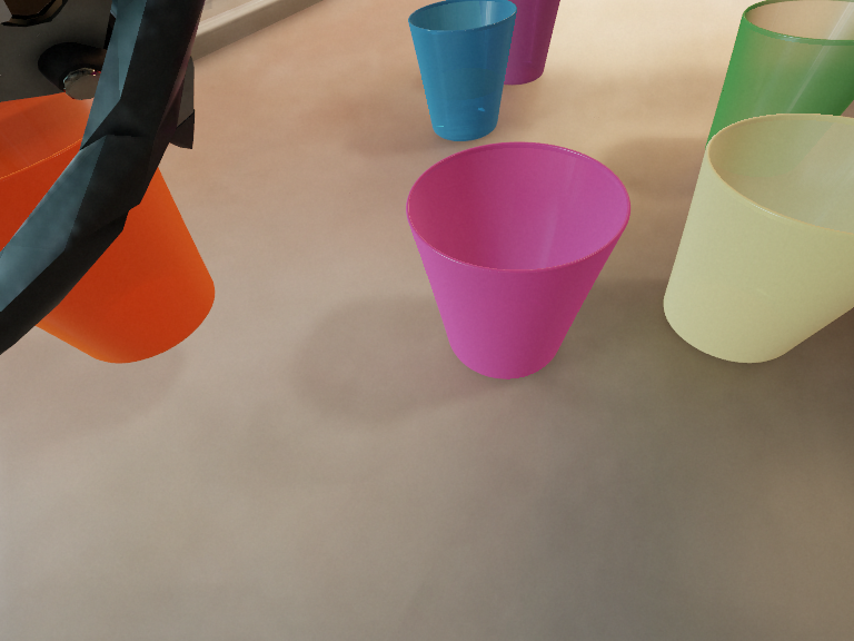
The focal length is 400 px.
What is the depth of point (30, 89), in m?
0.081
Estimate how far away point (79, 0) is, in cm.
7.2
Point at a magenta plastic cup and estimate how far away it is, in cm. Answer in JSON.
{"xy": [533, 229], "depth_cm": 19.5}
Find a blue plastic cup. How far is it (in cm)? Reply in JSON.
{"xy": [462, 41], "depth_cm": 27.5}
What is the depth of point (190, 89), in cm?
12.7
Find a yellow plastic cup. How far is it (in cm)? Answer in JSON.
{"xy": [792, 279], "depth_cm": 13.8}
